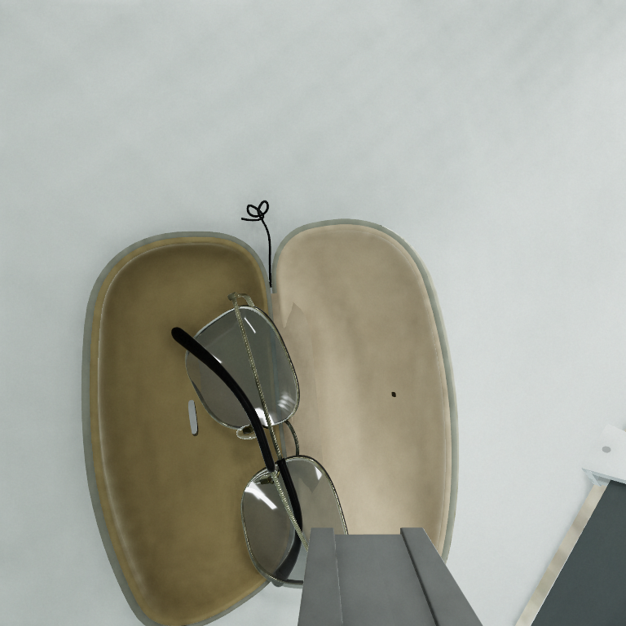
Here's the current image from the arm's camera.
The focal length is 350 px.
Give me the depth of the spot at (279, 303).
Roughly 168mm.

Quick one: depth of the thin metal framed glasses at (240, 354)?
Roughly 165mm.

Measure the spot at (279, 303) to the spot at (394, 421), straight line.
Roughly 82mm.

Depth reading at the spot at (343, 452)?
Roughly 189mm.

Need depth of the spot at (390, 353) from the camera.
Roughly 171mm.

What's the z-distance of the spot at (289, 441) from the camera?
Roughly 174mm.

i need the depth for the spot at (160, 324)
Roughly 157mm.

